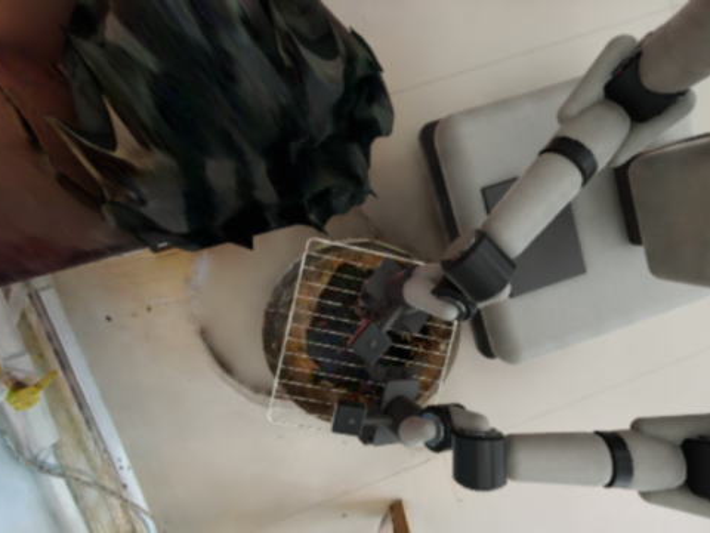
Depth-wise, of point (669, 14) and point (170, 117), the nearer is point (170, 117).
From where the picture was taken, point (352, 359) is about 85.6 cm away.
Between point (340, 209) and point (265, 507), the one closer to the camera is point (340, 209).
The distance from the camera to point (639, 501) is 100.1 cm.
Measured from the camera, point (65, 298) is 85.7 cm away.
The real-world distance between point (639, 501) and point (265, 507) is approximately 92.3 cm.
